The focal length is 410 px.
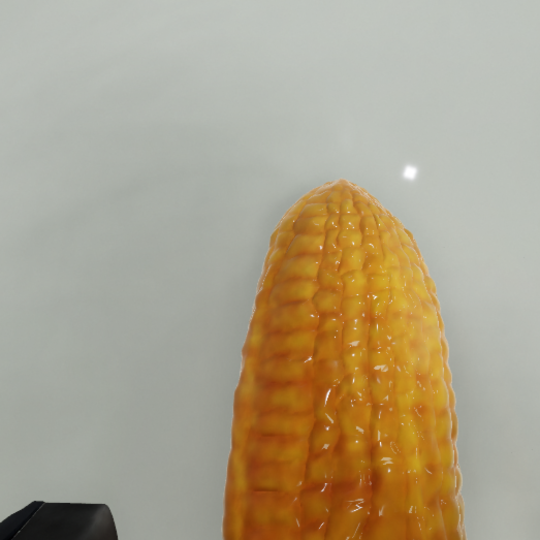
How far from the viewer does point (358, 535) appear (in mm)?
60

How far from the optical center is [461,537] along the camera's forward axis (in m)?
0.06

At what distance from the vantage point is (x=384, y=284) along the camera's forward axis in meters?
0.07

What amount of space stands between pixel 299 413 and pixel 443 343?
29 millimetres

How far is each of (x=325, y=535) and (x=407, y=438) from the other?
0.02 meters

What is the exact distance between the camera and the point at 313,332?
0.07 metres

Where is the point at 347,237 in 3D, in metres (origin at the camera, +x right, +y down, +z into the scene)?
(0.017, -0.004, 0.077)

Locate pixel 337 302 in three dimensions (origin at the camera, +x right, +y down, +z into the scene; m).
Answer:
(0.014, 0.007, 0.072)

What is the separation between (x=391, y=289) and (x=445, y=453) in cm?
2.7

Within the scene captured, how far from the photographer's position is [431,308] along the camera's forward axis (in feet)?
0.24

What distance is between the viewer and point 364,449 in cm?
6.3

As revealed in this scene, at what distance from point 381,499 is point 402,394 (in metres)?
0.01

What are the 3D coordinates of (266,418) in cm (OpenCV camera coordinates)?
(0.2, 2.4, 6.9)

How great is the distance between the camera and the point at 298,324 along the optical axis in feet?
0.24

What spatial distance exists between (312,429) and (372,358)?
0.54 inches

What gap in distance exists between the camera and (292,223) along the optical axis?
0.283 ft

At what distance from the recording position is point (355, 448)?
6.3 centimetres

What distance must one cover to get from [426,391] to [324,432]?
0.057ft
